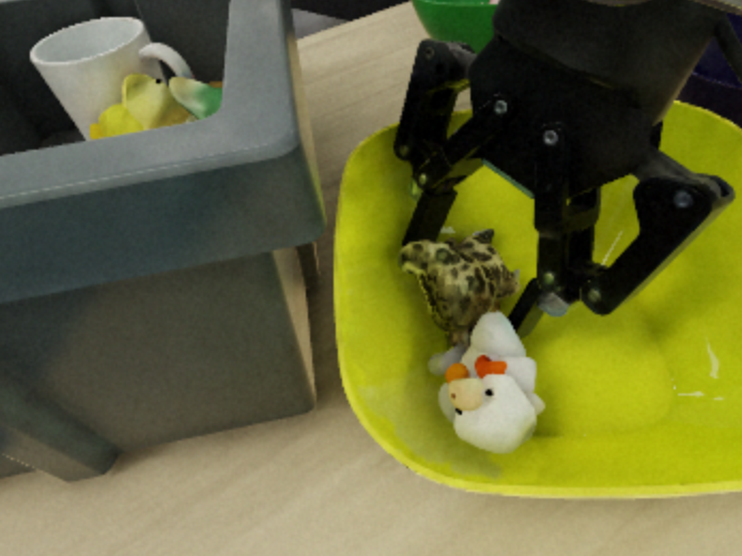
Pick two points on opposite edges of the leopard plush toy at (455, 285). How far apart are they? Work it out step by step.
Physical span ≈ 4.9 cm
Endpoints: (425, 304), (500, 257)
Span in the image = √((500 − 425)² + (304 − 257)²) = 89 px
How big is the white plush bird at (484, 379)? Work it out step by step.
Physical span ≈ 5.4 cm
Endpoints: (460, 342), (524, 442)
Span in the image = √((524 − 460)² + (442 − 342)²) = 119 px
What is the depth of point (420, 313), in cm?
25.4
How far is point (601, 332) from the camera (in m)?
0.249
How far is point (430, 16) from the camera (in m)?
0.390
